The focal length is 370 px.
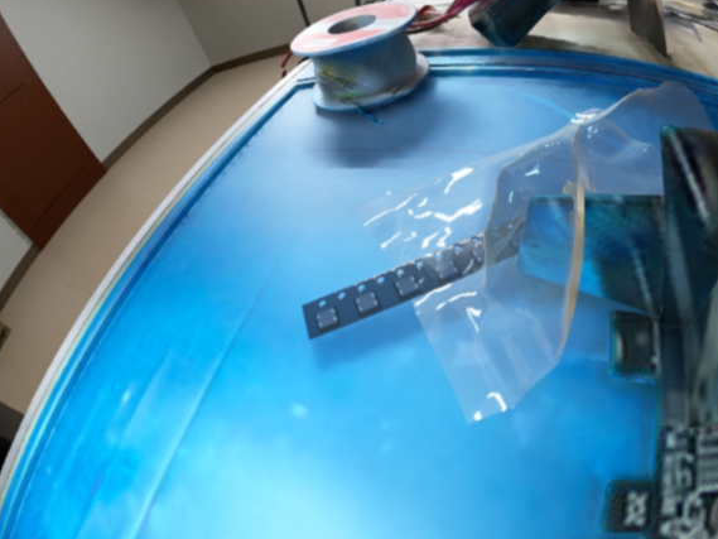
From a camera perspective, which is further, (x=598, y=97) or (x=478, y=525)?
(x=598, y=97)

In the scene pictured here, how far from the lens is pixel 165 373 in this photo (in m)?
0.08

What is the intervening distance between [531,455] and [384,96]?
0.13 metres

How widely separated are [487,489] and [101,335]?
0.385 ft

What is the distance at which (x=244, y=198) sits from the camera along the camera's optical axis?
12.0 centimetres

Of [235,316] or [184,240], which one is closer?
[235,316]

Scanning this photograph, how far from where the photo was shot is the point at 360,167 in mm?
112

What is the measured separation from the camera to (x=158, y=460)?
67 millimetres

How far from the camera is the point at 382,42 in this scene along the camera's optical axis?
11.6cm

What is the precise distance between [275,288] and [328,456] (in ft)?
0.14

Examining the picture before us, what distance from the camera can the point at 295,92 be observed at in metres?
0.17

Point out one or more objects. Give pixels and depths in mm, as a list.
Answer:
- solder wire spool (380,61): 122 mm
- clear plastic bag (482,350): 62 mm

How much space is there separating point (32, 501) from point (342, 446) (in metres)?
0.11

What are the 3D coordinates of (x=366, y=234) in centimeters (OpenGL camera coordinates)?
(0.2, 0.9, -9.2)

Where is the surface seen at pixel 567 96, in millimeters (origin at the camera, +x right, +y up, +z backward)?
(78, 65, -111)

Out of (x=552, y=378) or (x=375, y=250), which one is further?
(x=375, y=250)

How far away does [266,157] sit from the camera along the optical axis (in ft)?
0.44

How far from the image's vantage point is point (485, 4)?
0.14m
